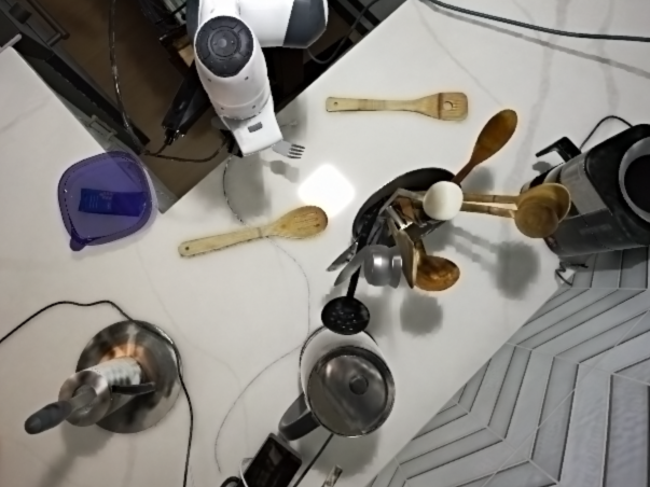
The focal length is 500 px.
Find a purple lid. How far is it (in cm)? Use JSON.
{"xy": [101, 202], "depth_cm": 96.5}
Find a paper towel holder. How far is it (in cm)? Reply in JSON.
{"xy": [118, 337], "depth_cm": 95.8}
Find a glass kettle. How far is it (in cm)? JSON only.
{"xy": [350, 365], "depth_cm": 73.0}
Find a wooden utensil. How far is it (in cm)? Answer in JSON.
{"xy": [500, 126], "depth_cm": 80.3}
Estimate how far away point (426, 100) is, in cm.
104.2
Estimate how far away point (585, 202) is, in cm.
79.8
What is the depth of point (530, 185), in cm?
96.8
